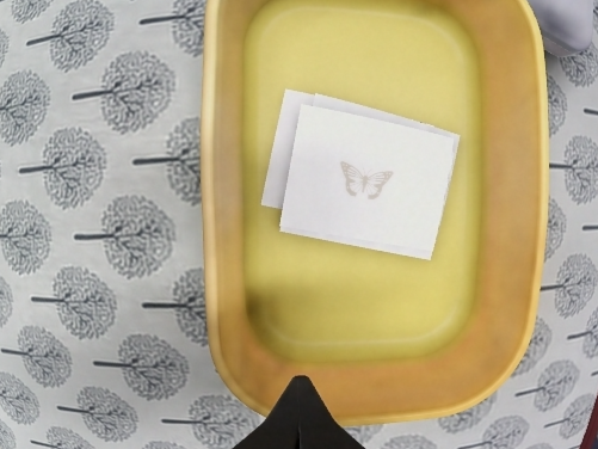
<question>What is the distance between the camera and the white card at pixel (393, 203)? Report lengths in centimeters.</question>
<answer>Maybe 21.0 centimeters.</answer>
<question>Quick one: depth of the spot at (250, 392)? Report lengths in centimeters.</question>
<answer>It's about 17.2 centimeters away.</answer>
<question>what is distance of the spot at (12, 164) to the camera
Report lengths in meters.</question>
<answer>About 0.209 meters.</answer>
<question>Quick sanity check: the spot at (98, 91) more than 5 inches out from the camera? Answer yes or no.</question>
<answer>yes</answer>
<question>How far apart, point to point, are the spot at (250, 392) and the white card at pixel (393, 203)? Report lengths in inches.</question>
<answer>Straight line: 5.0 inches.</answer>
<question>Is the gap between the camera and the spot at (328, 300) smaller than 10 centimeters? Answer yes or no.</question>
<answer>no</answer>
